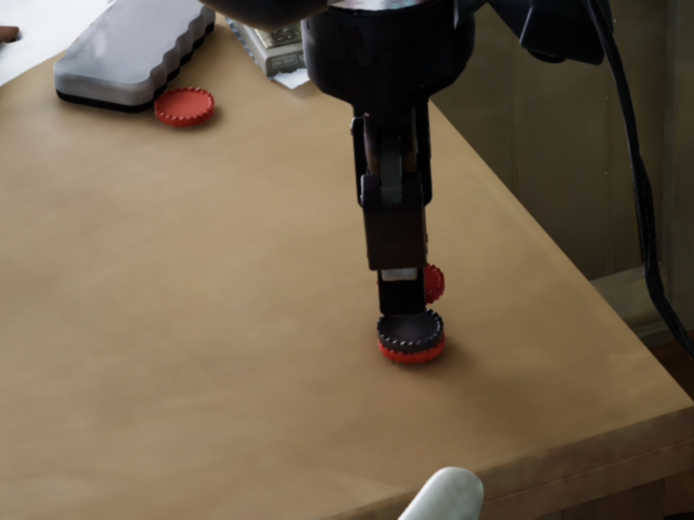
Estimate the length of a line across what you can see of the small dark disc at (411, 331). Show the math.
True size ≈ 3.2 cm
Edges: (377, 337), (443, 326)
Size in the image = √((443 - 377)² + (337 - 326)²) = 67 px
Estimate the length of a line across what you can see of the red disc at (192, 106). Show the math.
True size ≈ 3.2 cm
Edges: (154, 106), (214, 106)
Size in the image = 214 - 154 = 60 px
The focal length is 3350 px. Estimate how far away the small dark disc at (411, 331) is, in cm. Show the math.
Depth = focal length · true size / size in the image = 3350 · 3.2 / 67 = 160.0 cm
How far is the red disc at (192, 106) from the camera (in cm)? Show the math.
Depth = focal length · true size / size in the image = 3350 · 3.2 / 60 = 178.7 cm
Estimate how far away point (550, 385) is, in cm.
159.6
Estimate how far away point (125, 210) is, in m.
1.74
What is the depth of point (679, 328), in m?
1.40
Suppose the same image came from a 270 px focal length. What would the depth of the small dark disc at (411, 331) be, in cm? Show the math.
Depth = focal length · true size / size in the image = 270 · 3.2 / 67 = 12.9 cm
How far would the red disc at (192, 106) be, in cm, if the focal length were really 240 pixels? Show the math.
Depth = focal length · true size / size in the image = 240 · 3.2 / 60 = 12.8 cm
